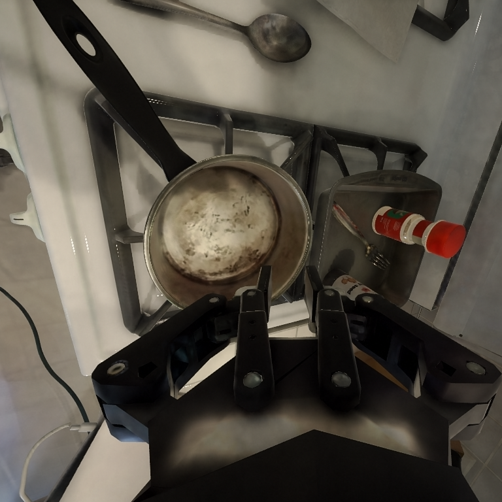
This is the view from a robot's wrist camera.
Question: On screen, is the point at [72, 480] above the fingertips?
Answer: No.

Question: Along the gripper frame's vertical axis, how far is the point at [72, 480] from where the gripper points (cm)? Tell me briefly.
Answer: 27.2 centimetres down in the wrist view.

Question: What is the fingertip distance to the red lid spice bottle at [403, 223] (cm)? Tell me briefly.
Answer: About 23.7 centimetres from the red lid spice bottle at [403, 223].

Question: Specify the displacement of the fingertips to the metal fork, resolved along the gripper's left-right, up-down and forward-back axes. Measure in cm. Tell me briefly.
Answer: 8.1 centimetres right, 0.4 centimetres up and 18.1 centimetres forward, gripper frame.

